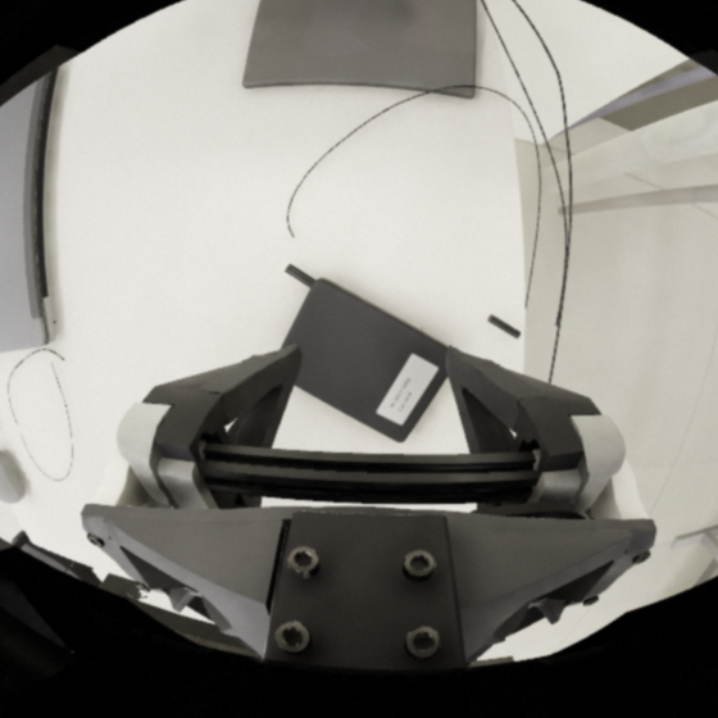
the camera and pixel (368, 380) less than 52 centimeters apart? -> yep
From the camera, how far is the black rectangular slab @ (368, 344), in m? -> It's 0.209 meters away.
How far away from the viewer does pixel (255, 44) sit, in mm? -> Looks like 161 millimeters.
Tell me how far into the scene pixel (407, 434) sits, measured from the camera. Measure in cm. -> Maybe 22.5 centimeters.
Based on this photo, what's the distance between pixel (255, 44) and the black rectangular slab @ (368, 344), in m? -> 0.211 meters or so.
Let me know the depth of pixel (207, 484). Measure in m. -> 0.088 meters.
